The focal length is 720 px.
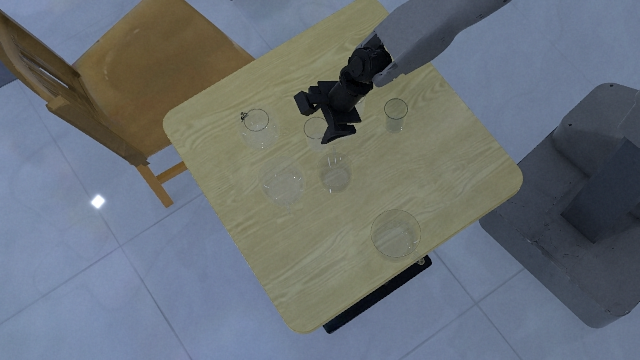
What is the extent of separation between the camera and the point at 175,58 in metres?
2.088

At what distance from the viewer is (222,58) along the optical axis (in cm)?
208.0

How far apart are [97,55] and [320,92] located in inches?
36.17

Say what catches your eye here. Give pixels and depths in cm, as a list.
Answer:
- clear glass container (329,168): 156.5 cm
- clear cup (286,190): 155.6 cm
- clear drinking glass (395,123): 154.1 cm

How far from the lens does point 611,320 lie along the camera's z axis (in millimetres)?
1989

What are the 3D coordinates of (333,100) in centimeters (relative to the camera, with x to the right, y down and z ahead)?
(2.7, -15.9, 143.4)

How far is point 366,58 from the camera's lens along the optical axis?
4.392 ft

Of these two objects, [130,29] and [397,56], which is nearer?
[397,56]

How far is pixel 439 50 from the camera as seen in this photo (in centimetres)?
135.3

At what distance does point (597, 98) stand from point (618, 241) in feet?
1.344

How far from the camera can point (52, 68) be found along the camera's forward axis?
1.922 metres

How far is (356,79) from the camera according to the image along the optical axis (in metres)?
1.367

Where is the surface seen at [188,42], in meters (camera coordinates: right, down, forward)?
(-0.387, -0.405, 2.106)

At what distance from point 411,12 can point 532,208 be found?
947mm

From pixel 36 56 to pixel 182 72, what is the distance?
0.400m

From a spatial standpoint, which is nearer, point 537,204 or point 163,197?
point 537,204

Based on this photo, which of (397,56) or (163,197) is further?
(163,197)

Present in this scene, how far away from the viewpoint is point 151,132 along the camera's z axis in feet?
6.576
